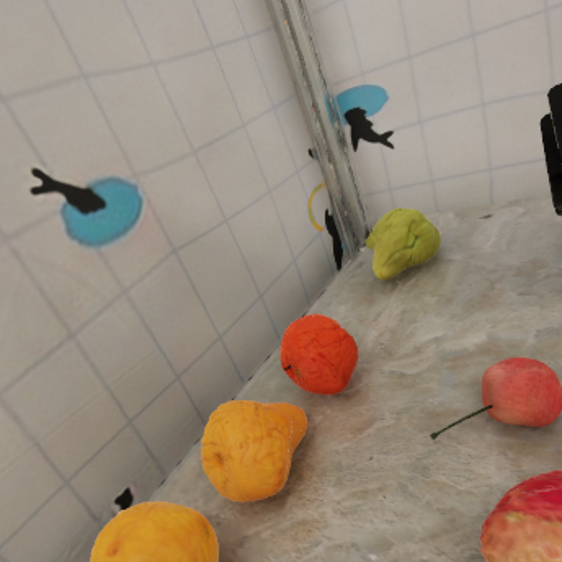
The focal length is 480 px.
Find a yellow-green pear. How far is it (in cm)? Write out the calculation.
Location: (399, 227)
Endpoints: (374, 251), (432, 224)
Size in pixels = √((432 − 374)² + (251 − 224)²) = 64 px
True size ≈ 7.2 cm
Distance from the camera = focal length × true size / size in pixels = 480 × 7.2 / 64 = 54.0 cm
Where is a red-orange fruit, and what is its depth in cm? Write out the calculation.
Location: (330, 353)
Endpoints: (282, 336), (352, 371)
Size in pixels = √((352 − 282)² + (371 − 336)²) = 78 px
True size ≈ 6.2 cm
Distance from the camera = focal length × true size / size in pixels = 480 × 6.2 / 78 = 38.2 cm
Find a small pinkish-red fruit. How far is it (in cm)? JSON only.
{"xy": [536, 394], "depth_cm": 27.2}
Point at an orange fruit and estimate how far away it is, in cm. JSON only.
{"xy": [142, 559], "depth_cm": 23.7}
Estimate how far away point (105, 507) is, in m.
0.408
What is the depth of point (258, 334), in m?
0.571
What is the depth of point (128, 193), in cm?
43.0
